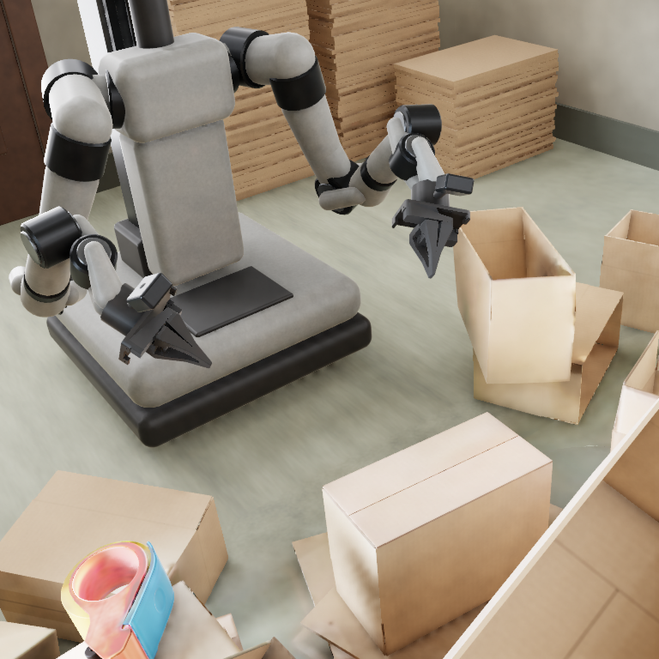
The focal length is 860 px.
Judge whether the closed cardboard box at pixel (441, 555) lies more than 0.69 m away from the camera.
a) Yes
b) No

a

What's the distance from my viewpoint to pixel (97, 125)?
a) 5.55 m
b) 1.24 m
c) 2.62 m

b

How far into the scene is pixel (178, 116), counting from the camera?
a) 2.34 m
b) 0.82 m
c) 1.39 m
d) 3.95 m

c

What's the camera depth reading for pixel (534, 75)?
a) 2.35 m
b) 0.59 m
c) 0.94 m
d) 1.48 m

a

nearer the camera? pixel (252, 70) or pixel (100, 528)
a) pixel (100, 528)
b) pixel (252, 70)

a

